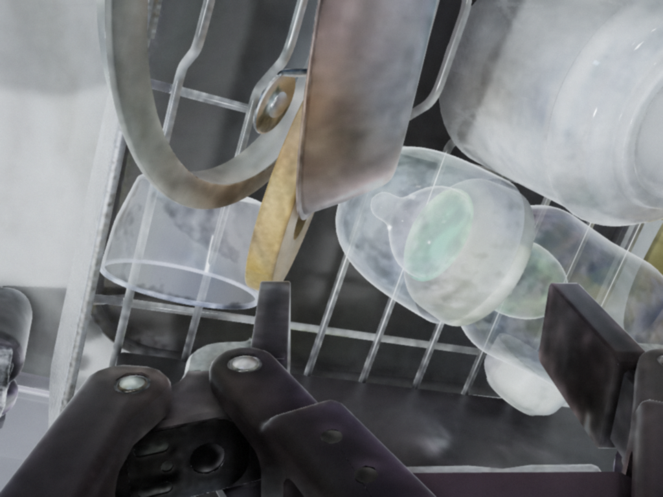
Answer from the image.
Centering the tool tip on the metal kitchen utensil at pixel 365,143 calls for a sideways translation of 0.008 m left.
For the TCP to aim directly at the spot at pixel 15,1, the required in-plane correction is 0.146 m left and 0.069 m up.
The lateral correction needed for the spot at pixel 129,124 is to the left.
Measured from the fingertips, the spot at pixel 298,165 is 0.052 m away.
Measured along the approach axis, the fingertips are short of the metal kitchen utensil by 0.039 m.
